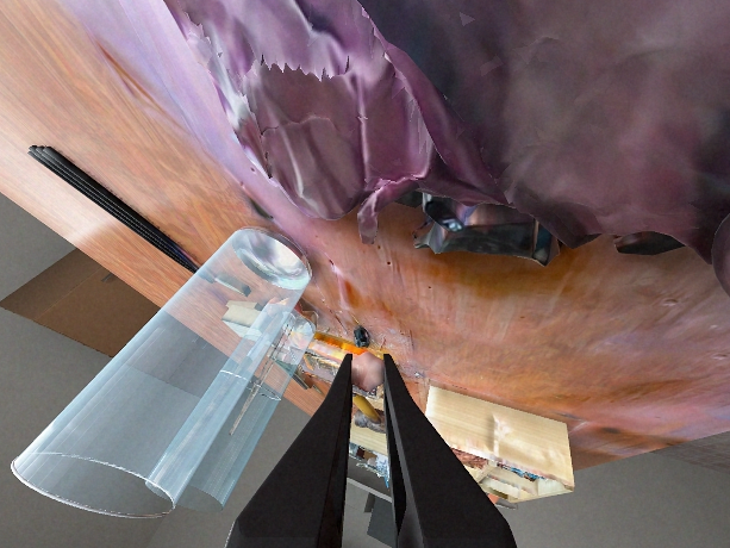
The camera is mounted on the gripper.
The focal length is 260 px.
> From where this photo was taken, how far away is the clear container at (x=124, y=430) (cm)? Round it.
11 centimetres
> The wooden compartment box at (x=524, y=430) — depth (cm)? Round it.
26 centimetres
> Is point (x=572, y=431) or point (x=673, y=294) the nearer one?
Point (x=673, y=294)
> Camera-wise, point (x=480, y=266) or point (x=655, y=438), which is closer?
Point (x=480, y=266)
